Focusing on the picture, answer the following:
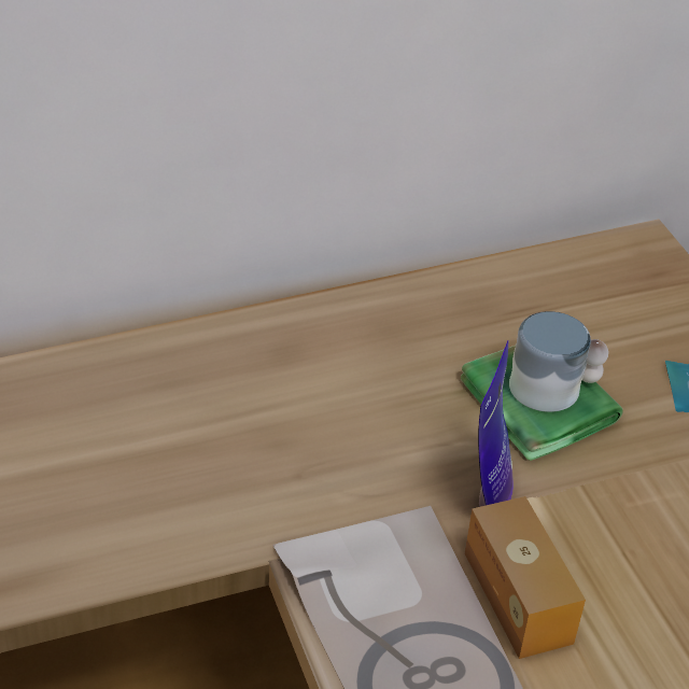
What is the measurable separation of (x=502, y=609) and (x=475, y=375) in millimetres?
369

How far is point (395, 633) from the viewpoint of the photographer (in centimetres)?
153.7

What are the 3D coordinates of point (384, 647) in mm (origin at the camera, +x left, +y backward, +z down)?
(-44, -1522, 328)

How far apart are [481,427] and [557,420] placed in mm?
231

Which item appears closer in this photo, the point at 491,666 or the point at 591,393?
the point at 491,666

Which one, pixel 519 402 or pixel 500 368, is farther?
pixel 519 402

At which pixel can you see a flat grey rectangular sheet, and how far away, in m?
[401, 572], 1.599 m

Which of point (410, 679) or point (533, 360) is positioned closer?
point (410, 679)

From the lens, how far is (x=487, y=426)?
1579 millimetres

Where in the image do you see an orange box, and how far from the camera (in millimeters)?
[514,586], 1496 millimeters

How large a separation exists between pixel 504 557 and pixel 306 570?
222mm

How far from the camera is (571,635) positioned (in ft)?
5.004

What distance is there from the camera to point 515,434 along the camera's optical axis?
1748 millimetres

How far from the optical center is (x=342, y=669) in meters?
1.499

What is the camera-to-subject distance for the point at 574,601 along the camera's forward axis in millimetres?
1485

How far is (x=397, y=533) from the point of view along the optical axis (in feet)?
5.394

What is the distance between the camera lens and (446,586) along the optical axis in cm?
158.9

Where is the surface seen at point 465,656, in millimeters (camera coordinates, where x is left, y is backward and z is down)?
(-131, -1519, 336)

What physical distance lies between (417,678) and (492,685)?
0.080 m
